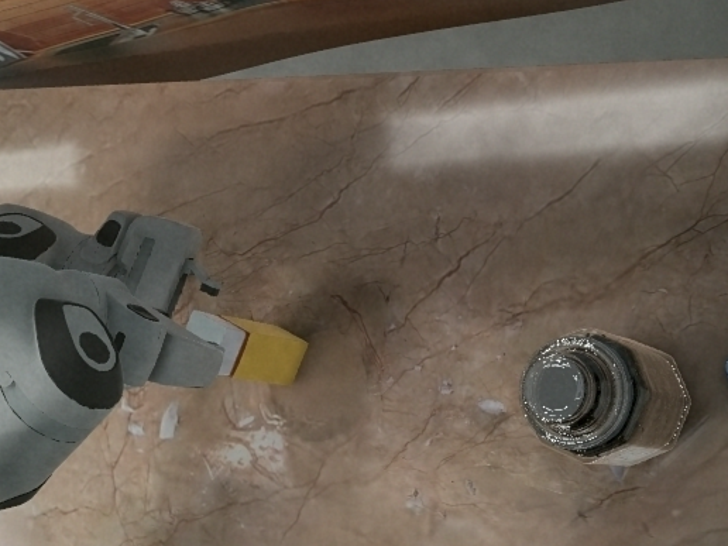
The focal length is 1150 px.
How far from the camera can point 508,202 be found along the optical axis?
1.201 metres

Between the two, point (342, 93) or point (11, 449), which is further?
point (342, 93)

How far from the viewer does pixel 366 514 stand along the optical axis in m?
1.237

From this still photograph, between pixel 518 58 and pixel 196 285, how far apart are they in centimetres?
91.5

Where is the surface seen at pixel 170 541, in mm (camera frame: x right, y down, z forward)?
(-235, 325, 1387)

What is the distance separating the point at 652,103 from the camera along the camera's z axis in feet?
3.703

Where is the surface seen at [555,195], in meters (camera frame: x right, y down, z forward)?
(0.194, -0.079, 1.172)

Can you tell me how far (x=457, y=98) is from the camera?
125.7 centimetres

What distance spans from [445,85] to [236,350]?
1.214 feet

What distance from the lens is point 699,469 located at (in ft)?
3.434

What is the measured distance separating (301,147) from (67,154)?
0.418 meters

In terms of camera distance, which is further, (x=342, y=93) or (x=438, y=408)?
(x=342, y=93)

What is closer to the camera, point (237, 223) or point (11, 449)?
point (11, 449)

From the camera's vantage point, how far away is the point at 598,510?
3.586 ft

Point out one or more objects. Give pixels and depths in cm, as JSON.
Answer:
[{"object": "yellow jar", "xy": [265, 361], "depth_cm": 127.0}, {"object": "glass jar", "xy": [629, 436], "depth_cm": 96.7}]

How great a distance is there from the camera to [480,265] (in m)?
1.207

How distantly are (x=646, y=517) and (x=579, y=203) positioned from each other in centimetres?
31.1

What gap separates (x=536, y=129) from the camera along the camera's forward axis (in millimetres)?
1196
